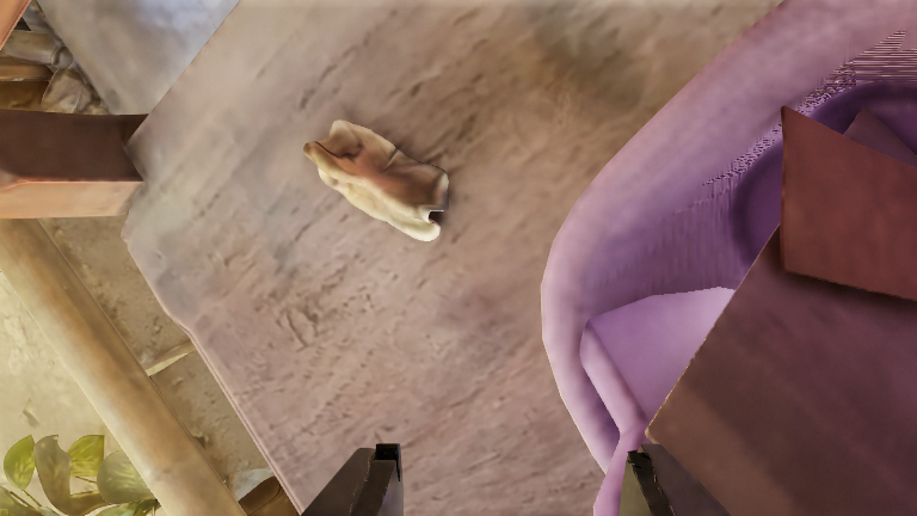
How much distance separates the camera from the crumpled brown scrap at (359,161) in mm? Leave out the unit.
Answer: 371
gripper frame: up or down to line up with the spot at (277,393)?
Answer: down
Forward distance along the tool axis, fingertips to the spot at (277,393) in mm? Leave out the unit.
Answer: 260
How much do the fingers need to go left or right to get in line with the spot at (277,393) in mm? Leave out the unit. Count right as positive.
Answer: -117
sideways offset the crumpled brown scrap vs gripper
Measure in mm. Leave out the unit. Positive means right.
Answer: -65
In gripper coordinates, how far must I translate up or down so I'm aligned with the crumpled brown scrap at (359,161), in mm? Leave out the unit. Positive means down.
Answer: 77
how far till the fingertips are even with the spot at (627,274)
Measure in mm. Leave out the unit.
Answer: 103
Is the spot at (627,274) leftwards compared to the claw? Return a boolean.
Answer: False
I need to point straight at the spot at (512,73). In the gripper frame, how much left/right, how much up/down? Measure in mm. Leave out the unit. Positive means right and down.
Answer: [5, 31]
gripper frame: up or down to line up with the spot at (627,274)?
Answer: down
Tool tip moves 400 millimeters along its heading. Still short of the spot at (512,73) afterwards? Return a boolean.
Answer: False
